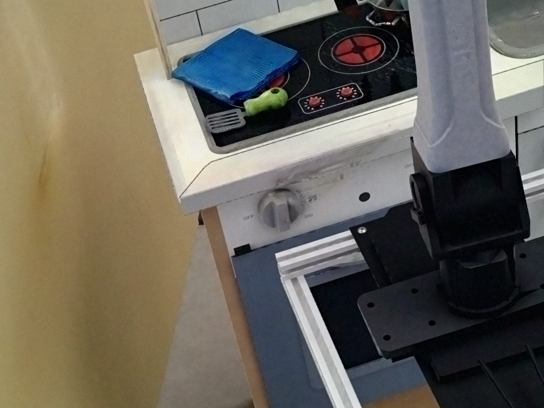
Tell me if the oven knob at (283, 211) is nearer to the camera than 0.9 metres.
no

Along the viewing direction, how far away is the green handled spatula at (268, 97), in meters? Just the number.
1.21

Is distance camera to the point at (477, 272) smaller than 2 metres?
yes

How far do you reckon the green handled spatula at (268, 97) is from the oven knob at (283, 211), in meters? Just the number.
0.12

